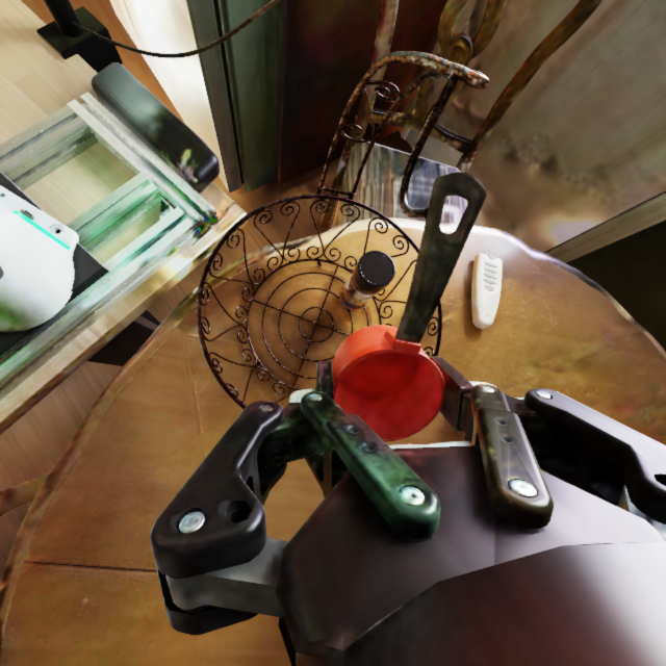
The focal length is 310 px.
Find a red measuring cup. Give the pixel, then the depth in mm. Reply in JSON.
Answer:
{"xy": [394, 393], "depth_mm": 185}

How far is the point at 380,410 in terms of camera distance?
0.581 feet

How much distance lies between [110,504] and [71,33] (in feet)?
2.39

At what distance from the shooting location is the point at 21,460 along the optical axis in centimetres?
101.0

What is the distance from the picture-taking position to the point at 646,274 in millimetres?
990

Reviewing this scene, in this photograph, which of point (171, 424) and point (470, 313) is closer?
point (171, 424)

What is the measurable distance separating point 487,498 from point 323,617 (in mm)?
46

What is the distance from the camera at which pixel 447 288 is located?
0.55 meters

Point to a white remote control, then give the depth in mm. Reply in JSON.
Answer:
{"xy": [485, 279], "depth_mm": 538}

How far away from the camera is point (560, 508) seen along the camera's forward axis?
72 mm

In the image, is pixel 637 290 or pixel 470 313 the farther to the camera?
pixel 637 290

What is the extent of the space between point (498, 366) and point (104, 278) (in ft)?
2.08

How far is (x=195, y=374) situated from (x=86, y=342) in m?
0.17

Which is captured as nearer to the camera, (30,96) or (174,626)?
(174,626)

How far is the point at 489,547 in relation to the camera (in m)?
0.06

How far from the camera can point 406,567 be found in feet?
0.20

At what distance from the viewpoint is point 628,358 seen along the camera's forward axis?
597 mm

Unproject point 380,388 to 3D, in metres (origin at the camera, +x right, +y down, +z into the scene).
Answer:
(0.028, 0.033, 0.184)

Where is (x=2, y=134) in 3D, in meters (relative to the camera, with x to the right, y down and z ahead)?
(-0.502, -0.301, 0.475)
